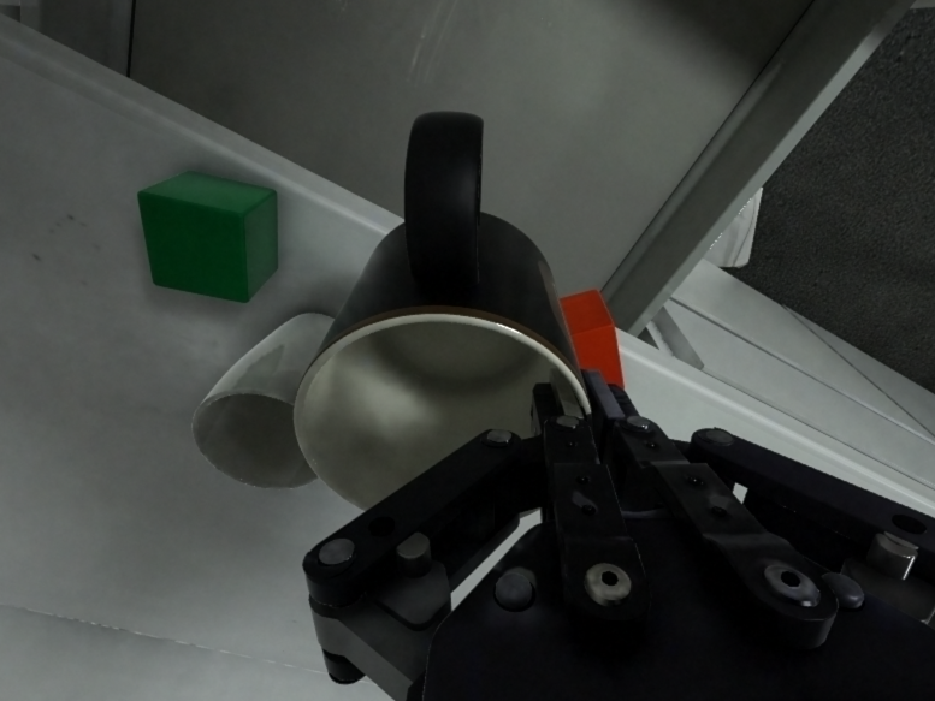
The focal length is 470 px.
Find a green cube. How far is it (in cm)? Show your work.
Pixel: (207, 251)
Opposite edges: (195, 293), (218, 177)
Size in pixels = √((218 − 195)² + (293 − 177)²) = 118 px
Physical size ≈ 6.6 cm
Depth = focal length × physical size ÷ size in pixels = 470 × 6.6 ÷ 118 = 26.3 cm
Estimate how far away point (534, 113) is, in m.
0.422
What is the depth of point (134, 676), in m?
0.521
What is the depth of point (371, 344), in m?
0.207
